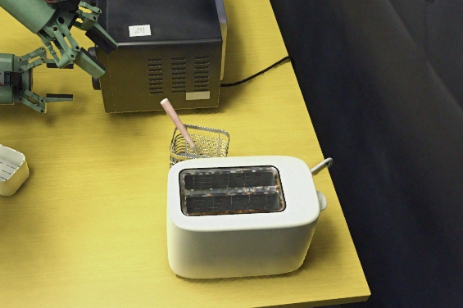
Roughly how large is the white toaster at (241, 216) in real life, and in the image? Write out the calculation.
Real size ≈ 22.2 cm
Endpoints: (167, 219), (320, 213)
Apparent size = √((320 − 167)² + (219 − 213)²) = 153 px
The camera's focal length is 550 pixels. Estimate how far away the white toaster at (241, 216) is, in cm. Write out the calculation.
Depth = focal length × real size / apparent size = 550 × 22.2 / 153 = 79.8 cm
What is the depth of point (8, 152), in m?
1.006
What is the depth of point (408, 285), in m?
1.195
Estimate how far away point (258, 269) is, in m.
0.872
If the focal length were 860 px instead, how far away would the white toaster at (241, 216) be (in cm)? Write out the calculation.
Depth = focal length × real size / apparent size = 860 × 22.2 / 153 = 124.8 cm
